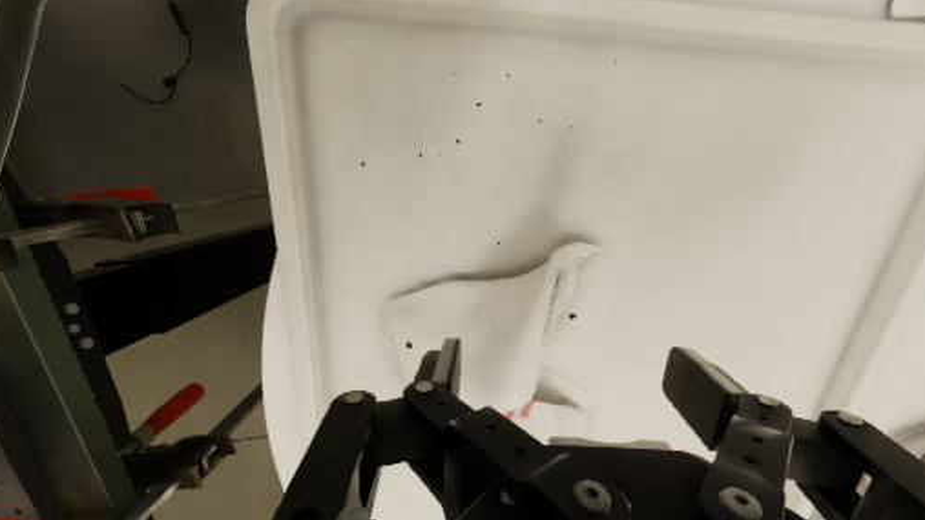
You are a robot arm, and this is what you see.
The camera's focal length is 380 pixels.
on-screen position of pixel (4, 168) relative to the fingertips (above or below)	Above.
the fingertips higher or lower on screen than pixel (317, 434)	Higher.
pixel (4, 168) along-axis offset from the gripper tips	12 centimeters.
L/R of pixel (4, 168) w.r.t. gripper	Left.
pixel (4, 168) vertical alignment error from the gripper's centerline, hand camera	8 centimeters up.
